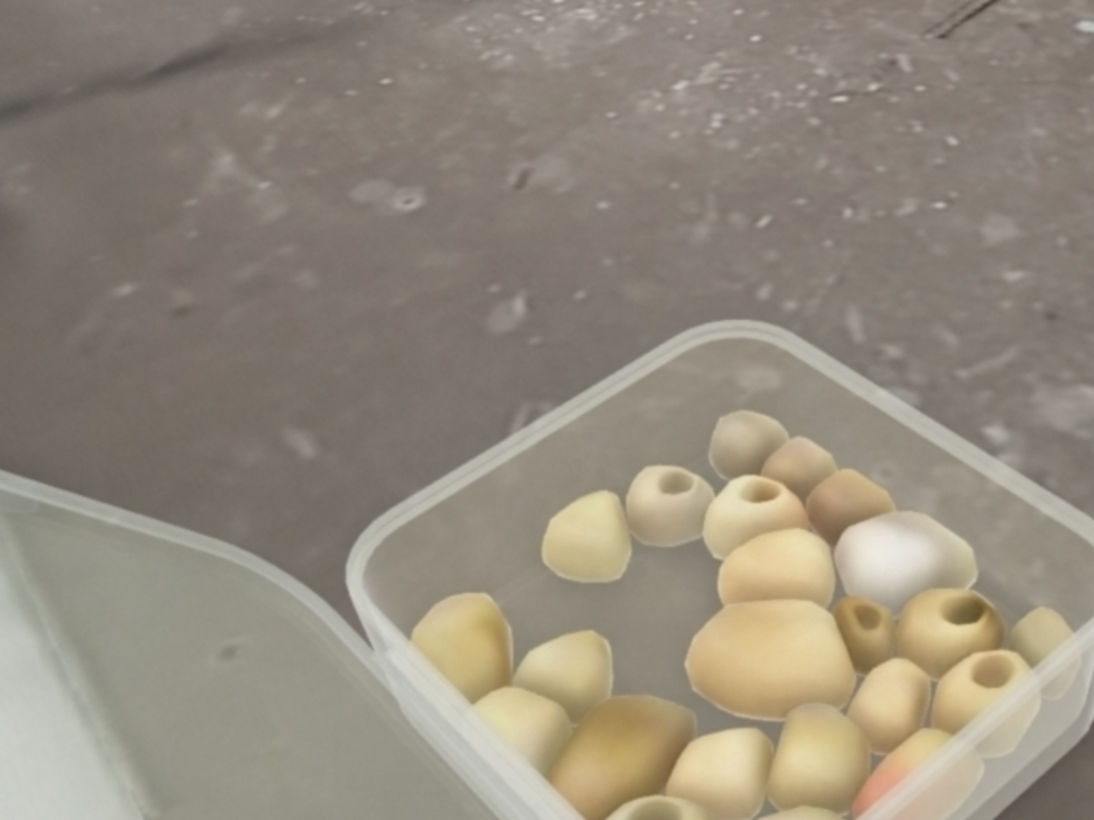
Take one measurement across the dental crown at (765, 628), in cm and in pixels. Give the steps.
Physical size ≈ 1.4 cm
Edge pixels: (691, 644), (832, 615)
Size in the image = √((832 − 691)² + (644 − 615)²) = 144 px
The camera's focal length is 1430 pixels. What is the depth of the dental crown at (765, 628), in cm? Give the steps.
Distance = focal length × physical size ÷ size in the image = 1430 × 1.4 ÷ 144 = 13.9 cm
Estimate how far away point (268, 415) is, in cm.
18.2
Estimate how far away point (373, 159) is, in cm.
22.4
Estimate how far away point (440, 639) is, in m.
0.139
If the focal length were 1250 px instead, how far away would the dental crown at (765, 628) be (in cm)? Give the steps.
Distance = focal length × physical size ÷ size in the image = 1250 × 1.4 ÷ 144 = 12.2 cm
